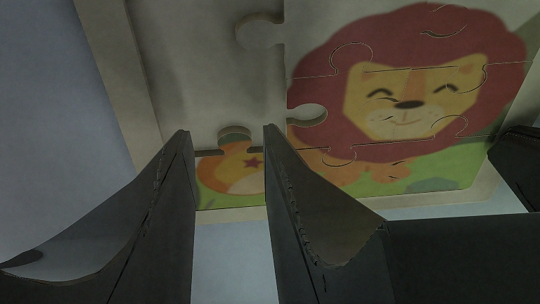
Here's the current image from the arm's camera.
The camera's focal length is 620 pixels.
The point at column 451, row 117 closer than 4 centimeters to the fingertips? Write 1 for yes and 0 for no. 0
The lion face puzzle tile @ column 425, row 108 closer than 9 centimeters to the fingertips? Write 1 for yes and 0 for no. 1
How far must I translate sideways so my jaws align with the point at column 426, row 160? Round it. 6 centimeters right
